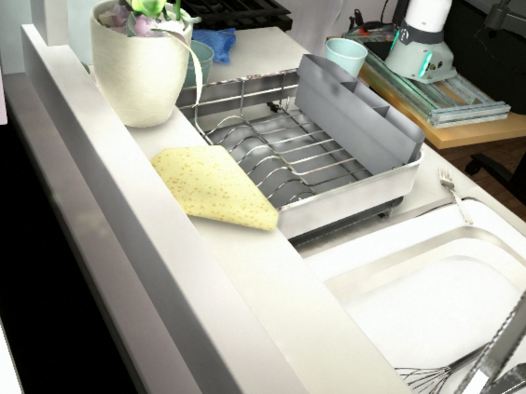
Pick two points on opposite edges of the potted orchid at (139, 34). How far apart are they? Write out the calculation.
Actual span ~ 9.1 cm
Edge pixels: (90, 32), (191, 38)
Span in pixels = sqrt((191 - 90)**2 + (38 - 32)**2) = 101 px
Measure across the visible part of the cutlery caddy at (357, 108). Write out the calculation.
Actual span ~ 10.8 cm
Edge pixels: (334, 139), (372, 90)
Span in pixels = sqrt((372 - 334)**2 + (139 - 90)**2) = 62 px
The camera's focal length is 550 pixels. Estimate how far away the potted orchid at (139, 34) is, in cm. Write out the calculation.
Distance = focal length * actual span / span in pixels = 550 * 9.1 / 101 = 49.6 cm
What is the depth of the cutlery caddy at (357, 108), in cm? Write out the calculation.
Distance = focal length * actual span / span in pixels = 550 * 10.8 / 62 = 95.8 cm
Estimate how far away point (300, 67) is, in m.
1.04
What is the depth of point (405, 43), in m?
1.57
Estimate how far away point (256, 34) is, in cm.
143.7
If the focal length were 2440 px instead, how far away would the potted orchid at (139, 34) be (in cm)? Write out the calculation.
Distance = focal length * actual span / span in pixels = 2440 * 9.1 / 101 = 219.8 cm
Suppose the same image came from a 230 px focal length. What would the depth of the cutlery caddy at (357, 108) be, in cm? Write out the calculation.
Distance = focal length * actual span / span in pixels = 230 * 10.8 / 62 = 40.1 cm
